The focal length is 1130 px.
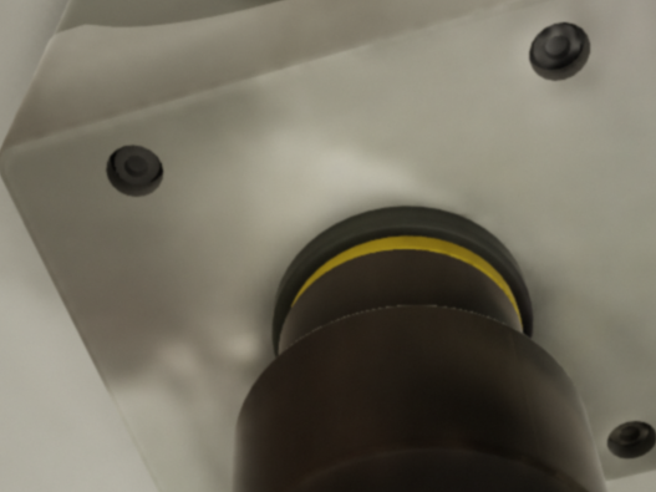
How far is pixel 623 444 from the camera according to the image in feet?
0.50

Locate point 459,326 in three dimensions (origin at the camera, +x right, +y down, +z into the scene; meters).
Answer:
(0.013, 0.008, 0.108)

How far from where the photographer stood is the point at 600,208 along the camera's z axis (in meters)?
0.13

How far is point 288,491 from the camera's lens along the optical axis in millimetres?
96

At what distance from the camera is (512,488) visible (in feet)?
0.31

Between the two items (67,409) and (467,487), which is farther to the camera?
(67,409)

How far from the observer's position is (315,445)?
9.8 cm

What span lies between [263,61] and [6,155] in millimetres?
31

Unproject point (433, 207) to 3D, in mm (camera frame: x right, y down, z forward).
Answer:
(12, -4, 132)

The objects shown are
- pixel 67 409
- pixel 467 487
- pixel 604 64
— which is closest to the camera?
pixel 467 487

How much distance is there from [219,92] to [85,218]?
0.02 meters

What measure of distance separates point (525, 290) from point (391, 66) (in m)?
0.03

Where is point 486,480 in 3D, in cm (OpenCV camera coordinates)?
(1.3, 2.0, 9.5)

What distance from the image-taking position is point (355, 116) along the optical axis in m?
0.13

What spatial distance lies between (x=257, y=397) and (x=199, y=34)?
0.05m

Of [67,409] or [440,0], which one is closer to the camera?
[440,0]

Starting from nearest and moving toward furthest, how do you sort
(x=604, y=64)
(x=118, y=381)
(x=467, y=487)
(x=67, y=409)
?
(x=467, y=487)
(x=604, y=64)
(x=118, y=381)
(x=67, y=409)

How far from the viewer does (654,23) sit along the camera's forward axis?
0.12 m

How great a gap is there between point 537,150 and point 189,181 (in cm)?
4.0

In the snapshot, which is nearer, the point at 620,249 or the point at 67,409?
the point at 620,249

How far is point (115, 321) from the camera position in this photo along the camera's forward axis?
0.14 metres

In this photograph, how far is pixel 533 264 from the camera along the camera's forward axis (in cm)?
13.6
